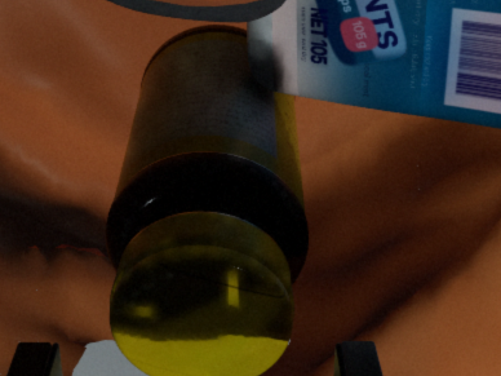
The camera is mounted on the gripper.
Q1. how far is the hand from the surface at [226, 374] at the finger tips
A1. 26 millimeters

